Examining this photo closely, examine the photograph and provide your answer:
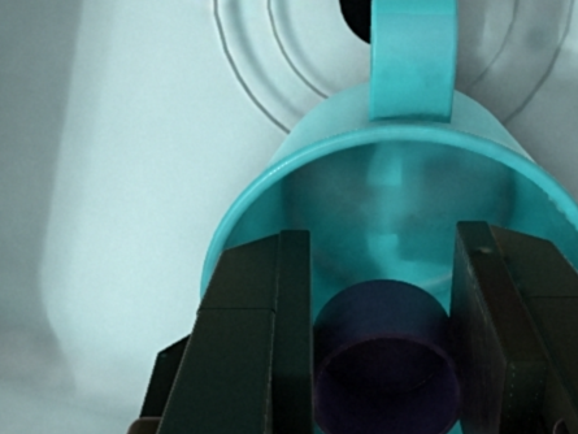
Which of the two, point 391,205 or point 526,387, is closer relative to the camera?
point 526,387

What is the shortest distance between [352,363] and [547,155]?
0.209 ft

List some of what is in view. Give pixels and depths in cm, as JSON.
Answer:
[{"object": "small dark purple cap", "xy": [396, 403], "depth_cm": 12.0}]

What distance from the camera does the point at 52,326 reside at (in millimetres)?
181

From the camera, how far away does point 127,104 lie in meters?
0.154

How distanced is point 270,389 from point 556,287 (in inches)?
1.45

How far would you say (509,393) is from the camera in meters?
0.082

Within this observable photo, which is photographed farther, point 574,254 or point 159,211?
point 159,211

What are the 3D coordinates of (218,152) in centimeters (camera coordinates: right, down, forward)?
(-1.4, -1.3, 15.7)

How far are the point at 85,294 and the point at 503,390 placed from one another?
11.6 centimetres

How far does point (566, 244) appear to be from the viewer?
119 mm

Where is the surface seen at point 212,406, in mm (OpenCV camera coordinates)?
(-7, 18, 76)

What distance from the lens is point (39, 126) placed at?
15.7 cm

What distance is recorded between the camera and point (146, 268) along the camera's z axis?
171 millimetres

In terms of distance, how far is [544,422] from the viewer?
0.082m

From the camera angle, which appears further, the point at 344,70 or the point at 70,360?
the point at 70,360

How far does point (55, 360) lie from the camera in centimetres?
18.2

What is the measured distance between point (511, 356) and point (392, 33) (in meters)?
0.046
